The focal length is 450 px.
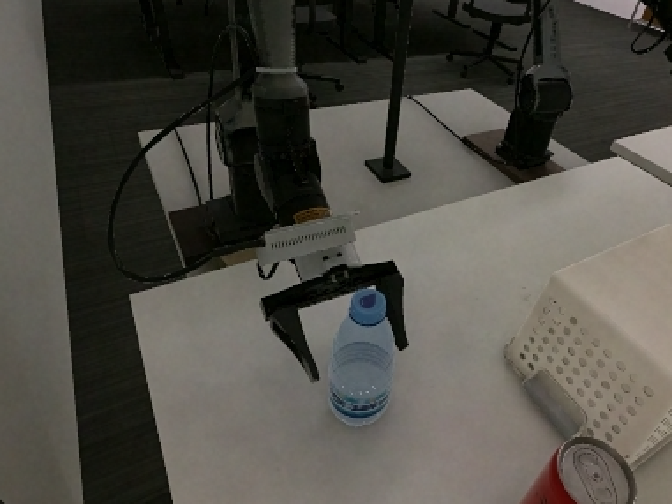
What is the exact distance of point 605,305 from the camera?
1.330ft

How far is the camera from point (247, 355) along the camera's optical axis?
1.775 feet

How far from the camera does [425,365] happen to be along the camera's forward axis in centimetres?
52.6

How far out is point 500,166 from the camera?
935mm

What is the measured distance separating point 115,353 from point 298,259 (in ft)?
3.87

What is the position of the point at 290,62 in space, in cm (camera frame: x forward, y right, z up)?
(45.5, -4.3, 19.1)

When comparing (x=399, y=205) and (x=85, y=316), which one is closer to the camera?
(x=399, y=205)

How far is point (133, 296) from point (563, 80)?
0.85 meters

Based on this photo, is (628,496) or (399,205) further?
(399,205)

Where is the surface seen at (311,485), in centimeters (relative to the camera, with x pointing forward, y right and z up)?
(43.3, -1.8, -21.6)

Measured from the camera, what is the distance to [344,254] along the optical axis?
0.45 metres

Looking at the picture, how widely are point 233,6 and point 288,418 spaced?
17.52 inches

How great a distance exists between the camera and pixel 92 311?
1.55m

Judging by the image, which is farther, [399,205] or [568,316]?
[399,205]

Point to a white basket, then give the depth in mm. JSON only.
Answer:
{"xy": [623, 284], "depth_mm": 427}

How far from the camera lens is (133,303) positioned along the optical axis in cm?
59.9

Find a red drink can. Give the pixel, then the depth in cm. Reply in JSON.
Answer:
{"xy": [554, 501], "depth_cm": 29.4}

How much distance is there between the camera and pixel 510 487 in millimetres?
423

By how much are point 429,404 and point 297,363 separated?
0.514 ft

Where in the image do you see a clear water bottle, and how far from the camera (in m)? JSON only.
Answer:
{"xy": [353, 340], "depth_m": 0.395}
